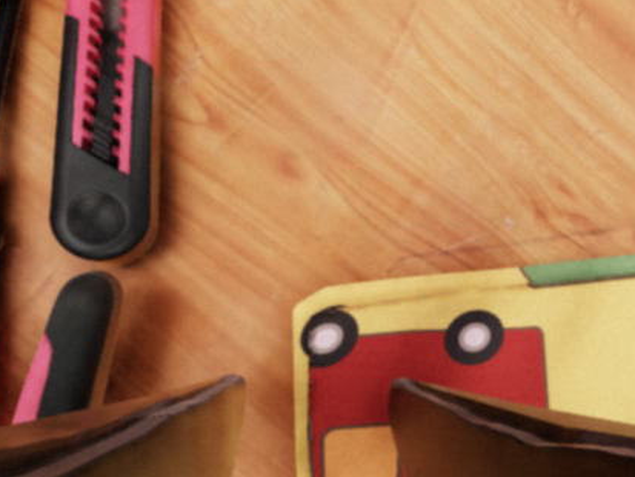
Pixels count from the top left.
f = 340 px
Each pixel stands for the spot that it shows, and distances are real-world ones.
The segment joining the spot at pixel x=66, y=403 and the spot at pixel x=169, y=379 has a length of 30mm.
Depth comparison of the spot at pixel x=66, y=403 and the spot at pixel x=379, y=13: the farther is the spot at pixel x=379, y=13.
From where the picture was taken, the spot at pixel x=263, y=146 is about 113mm away.
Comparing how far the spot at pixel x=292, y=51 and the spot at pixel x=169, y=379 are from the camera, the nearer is the spot at pixel x=169, y=379.
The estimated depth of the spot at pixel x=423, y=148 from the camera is 126mm.
